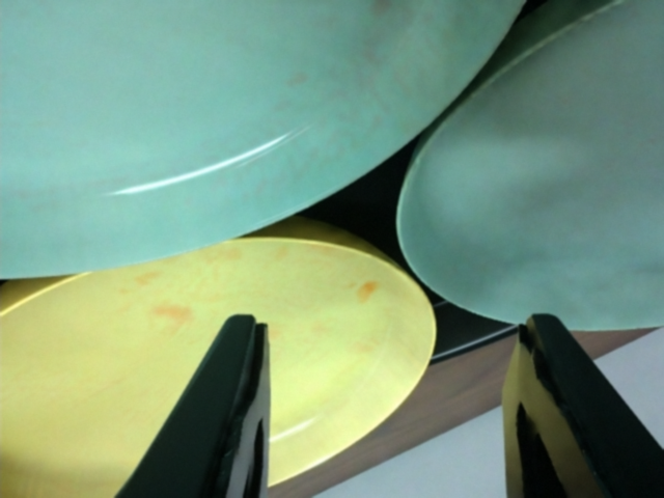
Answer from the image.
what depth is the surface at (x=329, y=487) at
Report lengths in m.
0.668
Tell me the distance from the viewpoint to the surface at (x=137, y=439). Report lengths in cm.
33.3
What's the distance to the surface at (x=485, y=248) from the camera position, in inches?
11.4
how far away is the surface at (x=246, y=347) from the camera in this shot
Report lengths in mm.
92
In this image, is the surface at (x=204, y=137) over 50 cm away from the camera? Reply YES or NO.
NO
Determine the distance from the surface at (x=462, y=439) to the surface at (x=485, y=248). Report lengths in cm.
32.6
